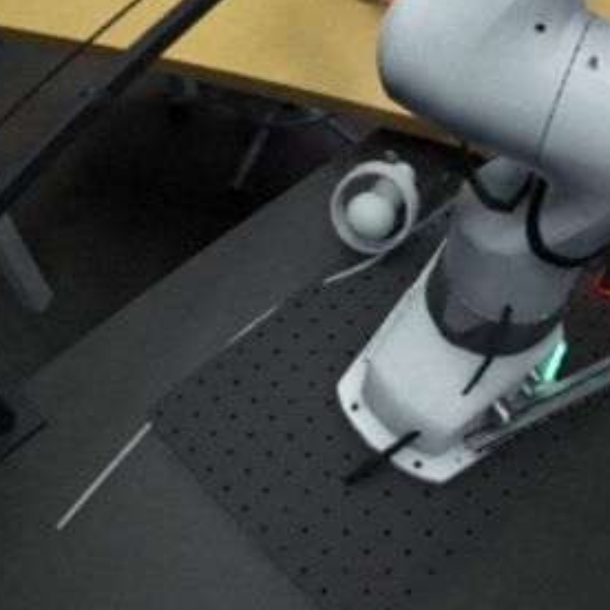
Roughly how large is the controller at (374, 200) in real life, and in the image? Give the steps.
True span ≈ 8.9 cm
Edge pixels: (348, 174), (407, 234)
Apparent span = √((407 − 348)² + (234 − 174)²) = 84 px
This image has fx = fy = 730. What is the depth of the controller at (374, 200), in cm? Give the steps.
Depth = focal length × true span ÷ apparent span = 730 × 8.9 ÷ 84 = 77.3 cm
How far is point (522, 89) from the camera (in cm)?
40.0
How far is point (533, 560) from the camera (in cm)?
60.9
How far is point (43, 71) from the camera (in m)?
2.359
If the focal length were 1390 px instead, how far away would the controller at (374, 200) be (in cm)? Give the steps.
Depth = focal length × true span ÷ apparent span = 1390 × 8.9 ÷ 84 = 147.3 cm
